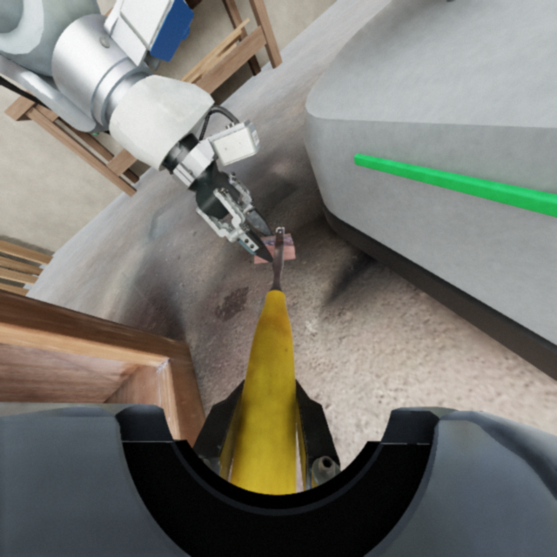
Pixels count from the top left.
(1) the depth at the spot at pixel (x=305, y=441), in m?
Solution: 0.074 meters
(2) the camera and the yellow handled chisel near (x=270, y=351) less than 0.09 meters apart? Write 1 for yes and 0 for no.
Solution: 0
(3) In this picture, how far from the camera is the spot at pixel (x=224, y=464), in m?
Solution: 0.074 meters
(4) Taking depth into account, what's the distance between the yellow handled chisel near (x=270, y=351) and the spot at pixel (x=531, y=15), in m?
Solution: 0.247 meters
(5) The spot at pixel (x=354, y=116) from the spot at pixel (x=54, y=52), distance, in m?
Solution: 0.242 meters
(6) How much distance separates the camera from the spot at pixel (x=354, y=116), in m?
Solution: 0.176 meters
(7) distance camera the spot at pixel (x=67, y=358)
(Unit: m)
Solution: 0.319 meters
(8) Find the distance between the spot at pixel (x=54, y=52) and the camera. (Unit: m)
Solution: 0.135 meters
